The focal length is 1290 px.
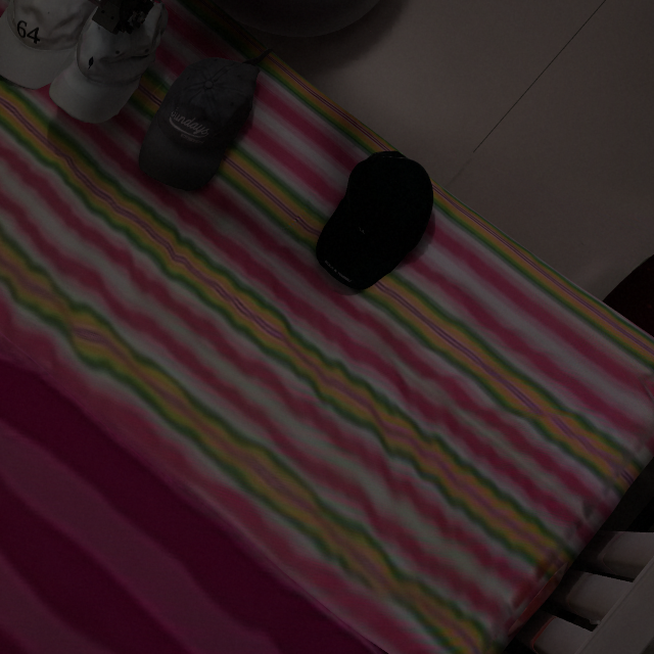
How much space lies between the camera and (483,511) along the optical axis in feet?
7.720

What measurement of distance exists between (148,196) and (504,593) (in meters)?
1.002

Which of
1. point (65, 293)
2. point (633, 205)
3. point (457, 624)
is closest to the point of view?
point (457, 624)

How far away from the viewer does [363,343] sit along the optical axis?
2432 mm

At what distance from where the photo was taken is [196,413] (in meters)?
2.416

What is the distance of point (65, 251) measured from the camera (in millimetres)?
2477

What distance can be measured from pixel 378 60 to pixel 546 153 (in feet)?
1.490

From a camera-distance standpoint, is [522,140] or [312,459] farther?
[522,140]

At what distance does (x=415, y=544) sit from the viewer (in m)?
2.353

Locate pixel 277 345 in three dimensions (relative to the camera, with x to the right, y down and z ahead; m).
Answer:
(-0.093, 0.036, 2.435)

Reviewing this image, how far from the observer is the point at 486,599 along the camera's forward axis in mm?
2316

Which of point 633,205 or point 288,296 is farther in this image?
point 633,205

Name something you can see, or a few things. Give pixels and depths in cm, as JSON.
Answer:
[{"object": "dark cap", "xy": [364, 230], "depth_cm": 239.2}, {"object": "grey cap", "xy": [186, 137], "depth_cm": 244.8}]

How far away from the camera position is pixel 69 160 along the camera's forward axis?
2.508 m

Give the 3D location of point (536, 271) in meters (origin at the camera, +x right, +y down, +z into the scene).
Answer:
(0.400, -0.106, 2.459)

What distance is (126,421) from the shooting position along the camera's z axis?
2.417m

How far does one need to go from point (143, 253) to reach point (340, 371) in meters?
0.441

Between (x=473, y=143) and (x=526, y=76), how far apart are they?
0.209 metres
